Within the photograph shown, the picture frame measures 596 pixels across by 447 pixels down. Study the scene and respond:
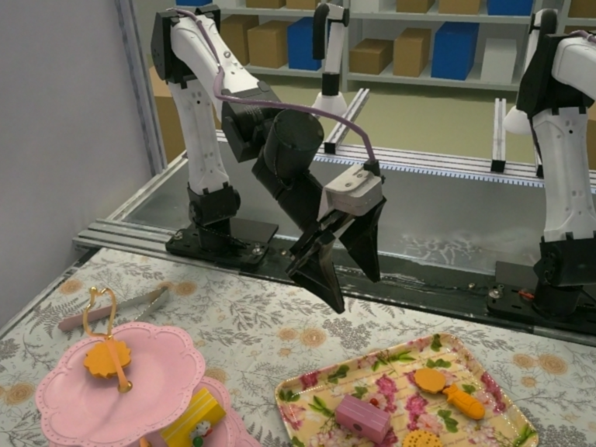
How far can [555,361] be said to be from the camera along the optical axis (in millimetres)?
777

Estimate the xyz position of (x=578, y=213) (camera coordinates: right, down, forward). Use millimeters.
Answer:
(406, -14, 754)

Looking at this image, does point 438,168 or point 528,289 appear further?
point 438,168

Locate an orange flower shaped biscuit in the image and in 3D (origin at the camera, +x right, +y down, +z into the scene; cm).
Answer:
(422, 379), at (17.7, 22.2, 73.9)

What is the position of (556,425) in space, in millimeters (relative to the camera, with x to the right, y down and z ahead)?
(340, 266, 687)

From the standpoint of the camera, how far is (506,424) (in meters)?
0.69

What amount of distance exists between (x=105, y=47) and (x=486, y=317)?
36.36 inches

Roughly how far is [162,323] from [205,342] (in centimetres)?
9.2

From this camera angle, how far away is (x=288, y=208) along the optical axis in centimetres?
62.9

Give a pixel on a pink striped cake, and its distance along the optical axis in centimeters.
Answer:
(359, 413), 67.9 centimeters

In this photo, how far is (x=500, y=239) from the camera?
103.1 cm

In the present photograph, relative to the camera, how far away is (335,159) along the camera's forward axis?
1366 millimetres

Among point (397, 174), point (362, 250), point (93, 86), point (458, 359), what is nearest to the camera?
point (362, 250)

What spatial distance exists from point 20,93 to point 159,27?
331 mm

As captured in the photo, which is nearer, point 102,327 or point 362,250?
point 362,250

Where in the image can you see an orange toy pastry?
[461, 397]

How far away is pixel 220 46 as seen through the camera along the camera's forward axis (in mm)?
724

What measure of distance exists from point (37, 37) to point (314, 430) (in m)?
0.81

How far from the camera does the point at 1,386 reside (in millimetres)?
776

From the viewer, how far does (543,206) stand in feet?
3.70
